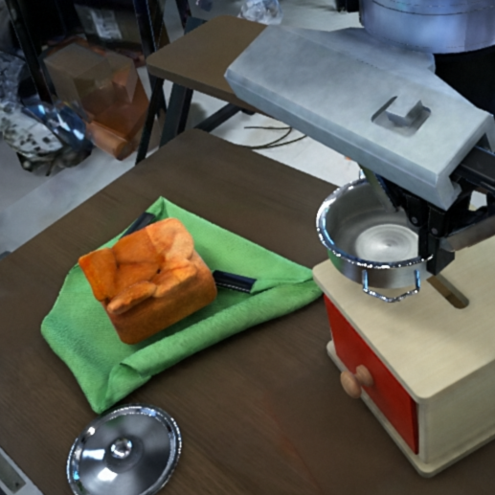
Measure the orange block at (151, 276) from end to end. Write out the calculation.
Real span ≈ 10.5 cm
Opposite edges: (101, 304), (197, 252)
Apparent span = √((197 - 101)² + (304 - 252)²) = 109 px
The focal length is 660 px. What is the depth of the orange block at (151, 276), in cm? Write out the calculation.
Distance = focal length · real span / apparent span = 660 · 10.5 / 109 = 63.6 cm
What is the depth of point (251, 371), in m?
0.607
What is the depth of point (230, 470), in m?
0.537
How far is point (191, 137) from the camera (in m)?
0.916
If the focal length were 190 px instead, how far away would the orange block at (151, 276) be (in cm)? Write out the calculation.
Distance = focal length · real span / apparent span = 190 · 10.5 / 109 = 18.3 cm
